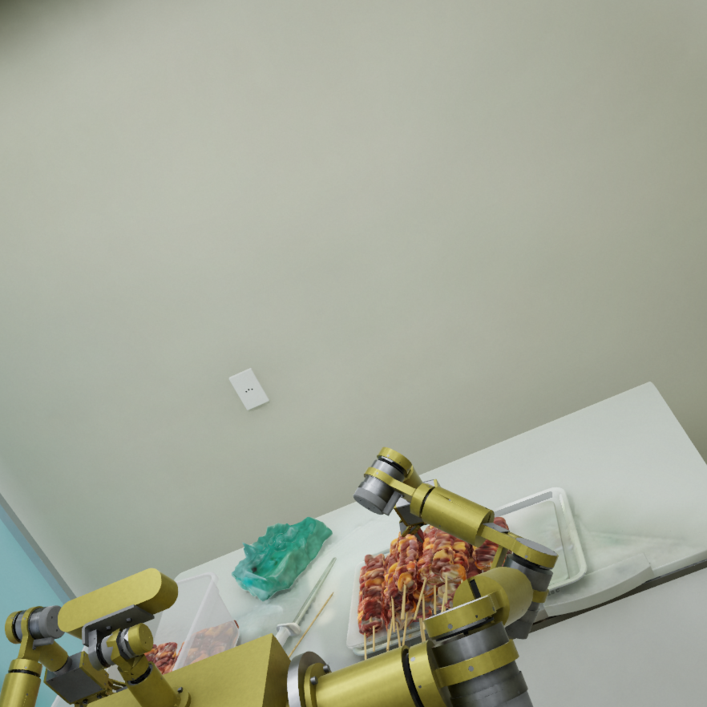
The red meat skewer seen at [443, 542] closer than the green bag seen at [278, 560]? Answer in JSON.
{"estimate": true}

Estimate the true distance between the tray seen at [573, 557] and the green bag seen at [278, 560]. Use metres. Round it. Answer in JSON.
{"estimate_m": 0.8}

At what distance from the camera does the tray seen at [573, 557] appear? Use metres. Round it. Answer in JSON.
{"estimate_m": 2.0}

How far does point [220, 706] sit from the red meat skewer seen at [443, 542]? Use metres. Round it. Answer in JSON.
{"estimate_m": 0.9}

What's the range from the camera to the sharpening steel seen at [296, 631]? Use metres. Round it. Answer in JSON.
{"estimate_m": 2.2}

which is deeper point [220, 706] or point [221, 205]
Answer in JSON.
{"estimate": "point [221, 205]"}

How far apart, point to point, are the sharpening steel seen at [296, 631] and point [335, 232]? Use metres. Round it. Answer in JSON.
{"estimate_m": 1.1}

